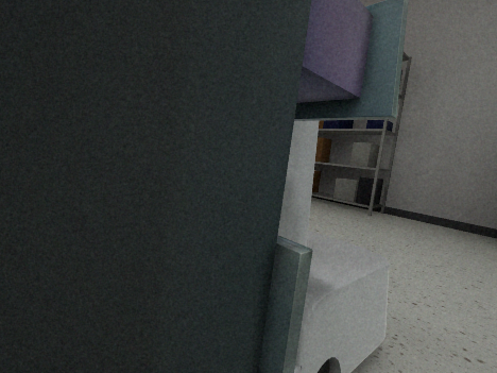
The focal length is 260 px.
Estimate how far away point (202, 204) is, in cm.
16.7
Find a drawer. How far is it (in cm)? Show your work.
Position in the image: (297, 259)
Edge pixels: (266, 318), (301, 323)
Span in pixels = sqrt((301 - 266)**2 + (323 - 318)**2) = 35 px
Physical span ~ 3.0 cm
Distance = focal length * physical span / span in pixels = 260 * 3.0 / 35 = 22.3 cm
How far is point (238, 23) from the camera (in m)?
0.163
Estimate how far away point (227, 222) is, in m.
0.184
